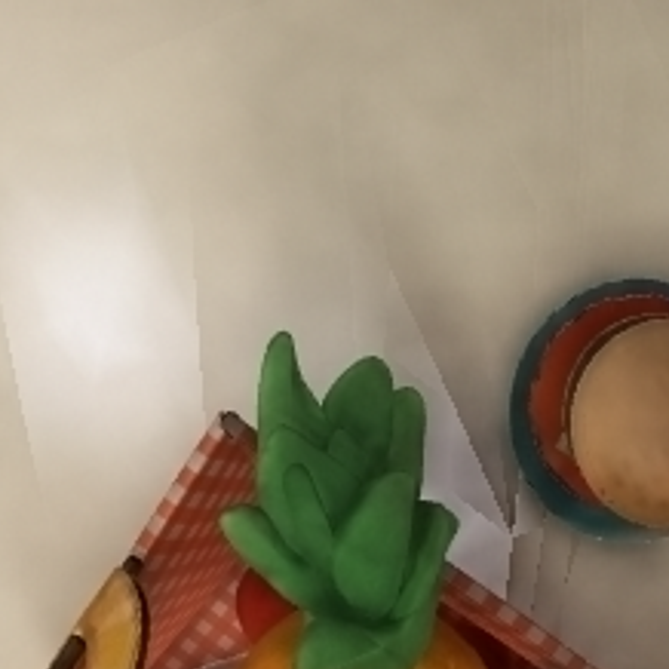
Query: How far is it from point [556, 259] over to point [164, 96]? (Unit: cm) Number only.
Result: 16.1
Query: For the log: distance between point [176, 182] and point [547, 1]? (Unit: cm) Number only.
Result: 16.2
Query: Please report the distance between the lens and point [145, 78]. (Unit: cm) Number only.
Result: 29.7
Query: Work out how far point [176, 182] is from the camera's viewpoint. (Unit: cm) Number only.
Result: 29.8
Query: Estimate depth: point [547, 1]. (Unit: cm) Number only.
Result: 29.9
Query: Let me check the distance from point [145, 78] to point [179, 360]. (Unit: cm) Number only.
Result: 11.0
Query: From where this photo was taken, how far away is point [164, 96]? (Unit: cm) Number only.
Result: 29.7
